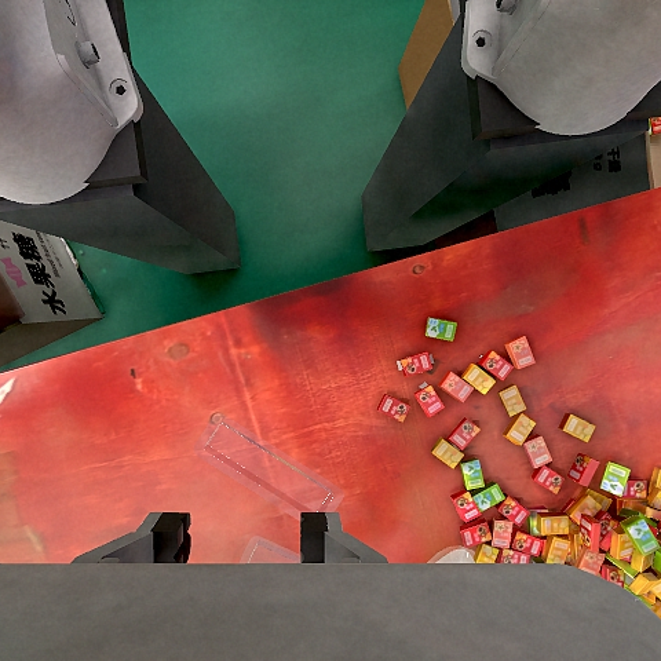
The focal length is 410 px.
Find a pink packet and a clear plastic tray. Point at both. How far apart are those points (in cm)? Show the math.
Pink packet: pixel (452, 384), depth ≈ 36.9 cm
Clear plastic tray: pixel (241, 466), depth ≈ 38.1 cm
Offset across the image ≈ 20.4 cm
Depth offset = 38.1 - 36.9 = 1.2 cm
Distance = sqrt(offset across the image^2 + depth offset^2) = sqrt(20.4^2 + 1.2^2) = 20.4 cm
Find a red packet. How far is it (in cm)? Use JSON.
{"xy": [590, 537], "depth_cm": 35.2}
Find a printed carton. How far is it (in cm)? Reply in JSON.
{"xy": [50, 300], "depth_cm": 86.3}
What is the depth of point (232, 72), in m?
1.024
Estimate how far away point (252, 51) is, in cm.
102.1
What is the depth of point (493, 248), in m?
0.369
